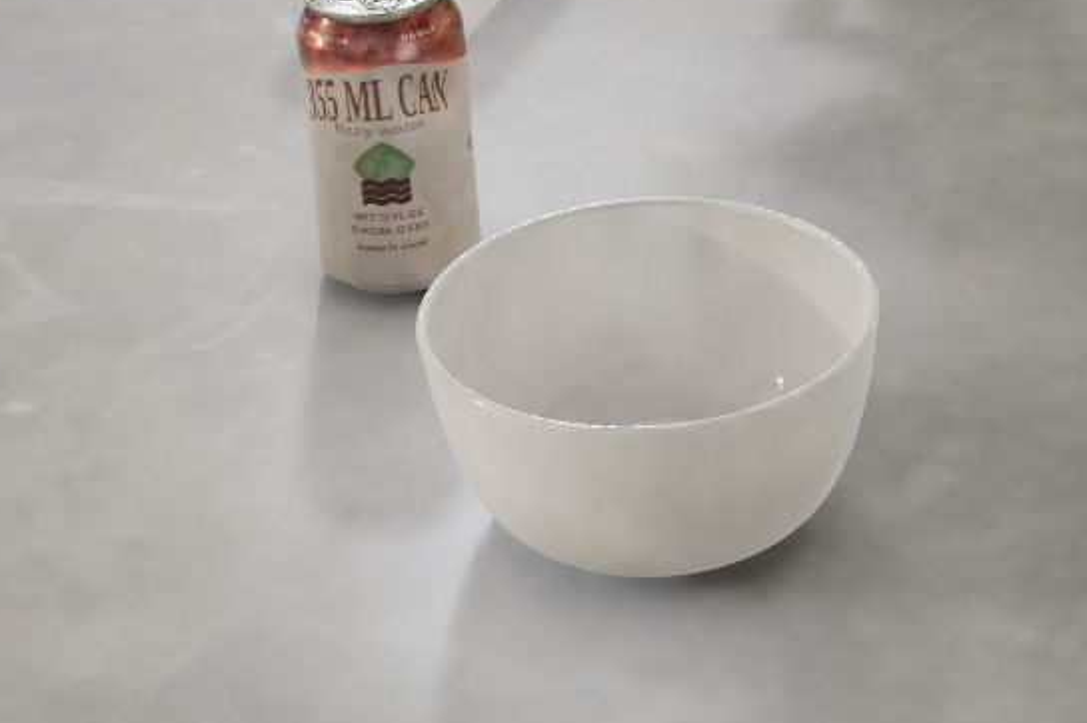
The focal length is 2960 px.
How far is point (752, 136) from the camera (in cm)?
126.4
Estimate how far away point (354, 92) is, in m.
1.123
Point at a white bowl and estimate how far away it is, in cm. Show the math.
Position in the image: (730, 358)
Endpoints: (430, 387), (869, 387)
Span in pixels = 869 − 430 = 439 px
True span ≈ 14.3 cm
Depth = focal length × true span / span in pixels = 2960 × 14.3 / 439 = 96.4 cm
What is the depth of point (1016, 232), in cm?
117.2
